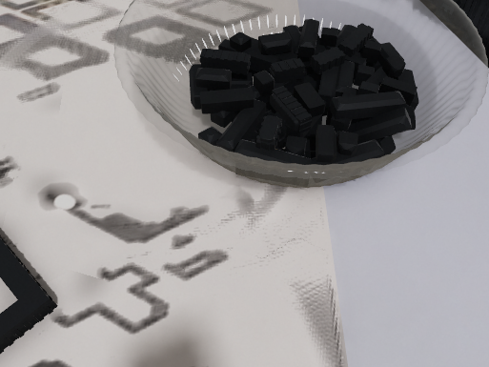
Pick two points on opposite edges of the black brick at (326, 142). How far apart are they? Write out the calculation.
True span ≈ 1.5 cm
Edge pixels: (326, 124), (326, 162)
Apparent span = 162 - 124 = 38 px
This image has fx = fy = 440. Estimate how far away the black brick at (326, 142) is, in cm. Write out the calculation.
Depth = focal length × true span / apparent span = 440 × 1.5 / 38 = 17.4 cm
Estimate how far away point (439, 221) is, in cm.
17.5
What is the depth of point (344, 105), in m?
0.18
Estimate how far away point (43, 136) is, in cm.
20.0
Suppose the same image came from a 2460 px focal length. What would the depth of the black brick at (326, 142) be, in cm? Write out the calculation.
Depth = focal length × true span / apparent span = 2460 × 1.5 / 38 = 97.1 cm
